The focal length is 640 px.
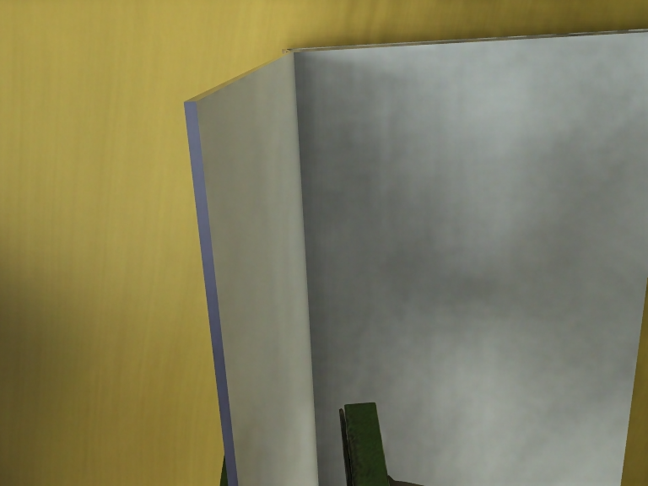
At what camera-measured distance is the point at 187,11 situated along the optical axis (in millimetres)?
249

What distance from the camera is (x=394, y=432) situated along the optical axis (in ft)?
0.928

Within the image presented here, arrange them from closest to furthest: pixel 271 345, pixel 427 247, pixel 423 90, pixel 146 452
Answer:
pixel 271 345 < pixel 423 90 < pixel 427 247 < pixel 146 452

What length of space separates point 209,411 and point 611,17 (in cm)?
25.1

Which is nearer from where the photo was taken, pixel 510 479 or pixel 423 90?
pixel 423 90

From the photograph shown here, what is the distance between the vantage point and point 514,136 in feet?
0.802

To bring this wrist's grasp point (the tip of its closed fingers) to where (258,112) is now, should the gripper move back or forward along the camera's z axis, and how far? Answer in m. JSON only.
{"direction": "back", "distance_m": 0.019}

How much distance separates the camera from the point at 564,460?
0.298 m

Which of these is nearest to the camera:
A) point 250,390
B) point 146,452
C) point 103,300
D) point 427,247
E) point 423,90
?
point 250,390

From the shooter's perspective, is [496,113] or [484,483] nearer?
[496,113]

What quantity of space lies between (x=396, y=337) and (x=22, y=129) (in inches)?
6.86

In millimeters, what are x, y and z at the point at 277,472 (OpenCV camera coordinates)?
(-11, 53, 147)

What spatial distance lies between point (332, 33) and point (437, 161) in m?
0.068

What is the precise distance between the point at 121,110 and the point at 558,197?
18.0 cm

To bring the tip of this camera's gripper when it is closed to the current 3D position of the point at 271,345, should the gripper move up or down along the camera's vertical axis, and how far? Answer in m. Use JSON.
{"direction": "up", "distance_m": 0.027}

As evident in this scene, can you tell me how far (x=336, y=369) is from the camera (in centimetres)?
26.9

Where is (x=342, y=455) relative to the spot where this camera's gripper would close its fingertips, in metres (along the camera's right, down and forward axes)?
(0.013, 0.045, 0.129)

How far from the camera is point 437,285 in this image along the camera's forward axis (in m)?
0.262

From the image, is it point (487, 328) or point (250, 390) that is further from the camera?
point (487, 328)

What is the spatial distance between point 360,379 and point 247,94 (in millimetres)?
176

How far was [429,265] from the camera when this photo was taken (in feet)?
0.848

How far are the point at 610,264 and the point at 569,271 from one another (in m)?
0.018

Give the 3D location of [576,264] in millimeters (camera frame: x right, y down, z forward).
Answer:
(105, 9, 265)

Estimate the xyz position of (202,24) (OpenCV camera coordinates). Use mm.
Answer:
(-48, -86, 251)

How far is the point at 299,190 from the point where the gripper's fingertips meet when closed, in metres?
0.106

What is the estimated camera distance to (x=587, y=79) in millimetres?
240

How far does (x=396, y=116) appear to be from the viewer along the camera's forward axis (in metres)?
0.237
